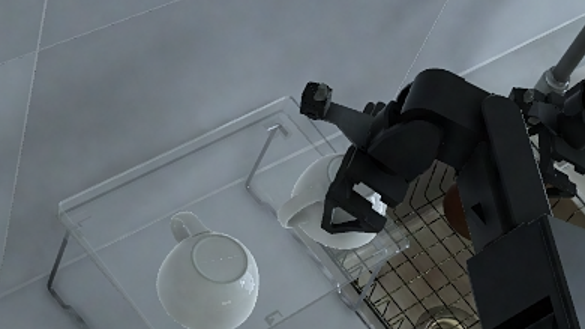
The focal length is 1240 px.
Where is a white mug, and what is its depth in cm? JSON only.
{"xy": [228, 283], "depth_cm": 121.8}
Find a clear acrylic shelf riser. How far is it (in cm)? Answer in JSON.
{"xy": [266, 164], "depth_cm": 138.9}
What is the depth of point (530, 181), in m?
1.134
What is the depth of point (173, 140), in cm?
132.7
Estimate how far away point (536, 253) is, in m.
1.068
